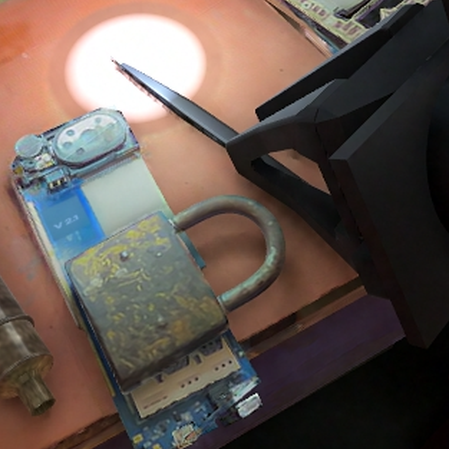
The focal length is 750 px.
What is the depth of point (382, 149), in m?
0.190
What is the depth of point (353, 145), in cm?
18.6
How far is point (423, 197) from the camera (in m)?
0.202
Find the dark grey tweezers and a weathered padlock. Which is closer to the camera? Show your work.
Dark grey tweezers: pixel (202, 122), depth ~ 30.4 cm
Weathered padlock: pixel (171, 319), depth ~ 24.6 cm
Depths: 24.6 < 30.4
Answer: weathered padlock
